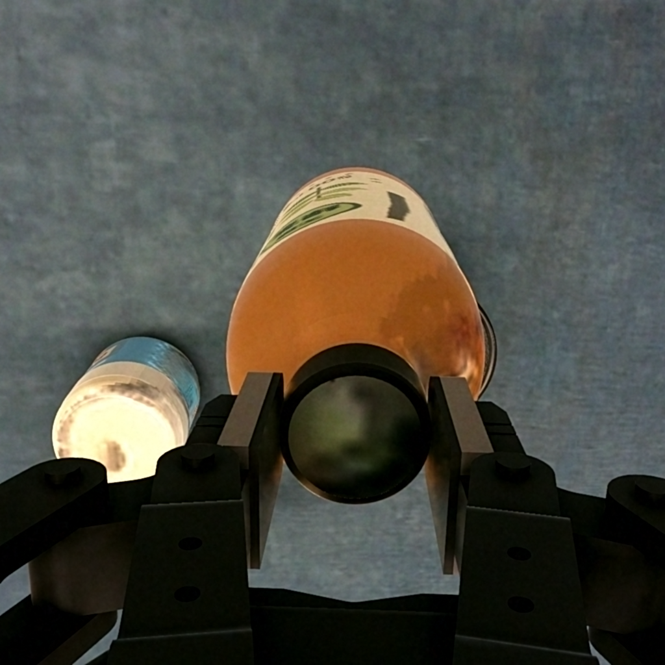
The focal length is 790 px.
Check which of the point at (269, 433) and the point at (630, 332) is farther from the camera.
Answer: the point at (630, 332)
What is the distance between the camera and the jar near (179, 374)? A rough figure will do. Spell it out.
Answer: fifty centimetres
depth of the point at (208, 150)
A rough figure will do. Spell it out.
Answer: forty-nine centimetres
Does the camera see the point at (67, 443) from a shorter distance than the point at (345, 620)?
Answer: no
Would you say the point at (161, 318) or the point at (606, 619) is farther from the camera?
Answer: the point at (161, 318)
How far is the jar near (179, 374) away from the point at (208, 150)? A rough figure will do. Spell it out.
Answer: fourteen centimetres
